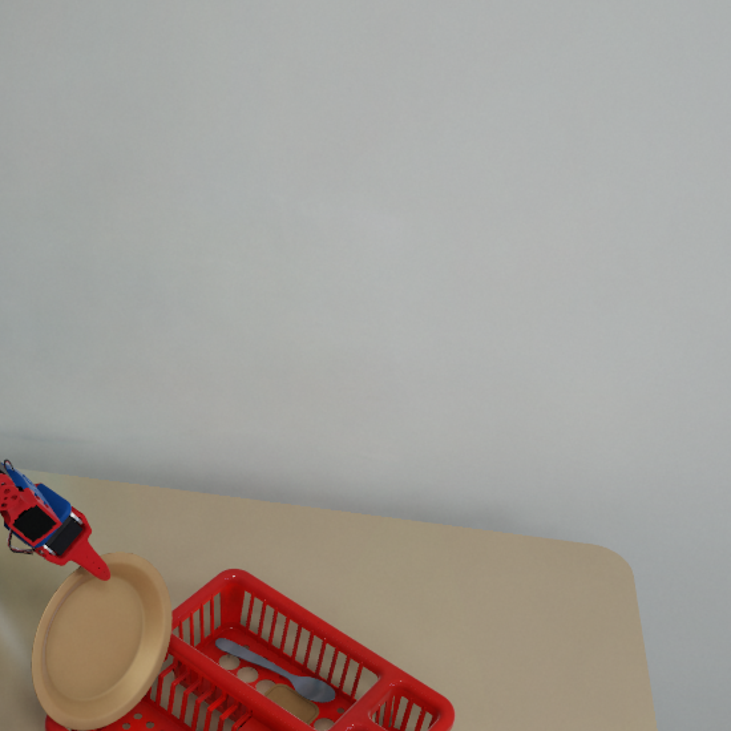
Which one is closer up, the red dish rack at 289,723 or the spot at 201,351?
the red dish rack at 289,723
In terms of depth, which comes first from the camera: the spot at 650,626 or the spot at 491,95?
the spot at 491,95
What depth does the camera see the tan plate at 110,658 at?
1.19 metres
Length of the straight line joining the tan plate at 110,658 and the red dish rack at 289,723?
0.18 metres
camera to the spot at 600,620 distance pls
1.43 metres
